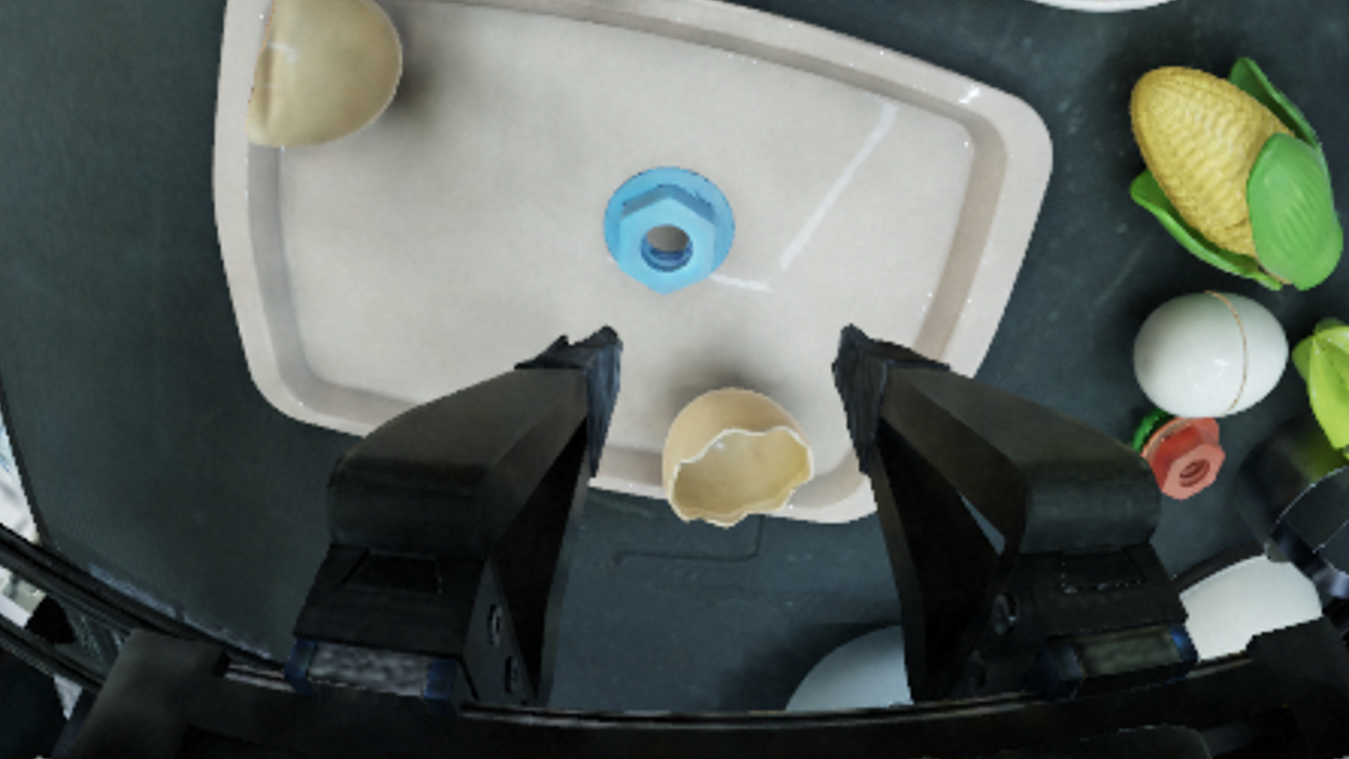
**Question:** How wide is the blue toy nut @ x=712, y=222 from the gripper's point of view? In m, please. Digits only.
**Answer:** 0.034

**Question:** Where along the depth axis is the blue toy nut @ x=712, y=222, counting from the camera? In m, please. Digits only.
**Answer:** 0.173

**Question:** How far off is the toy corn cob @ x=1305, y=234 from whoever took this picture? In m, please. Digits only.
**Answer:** 0.136

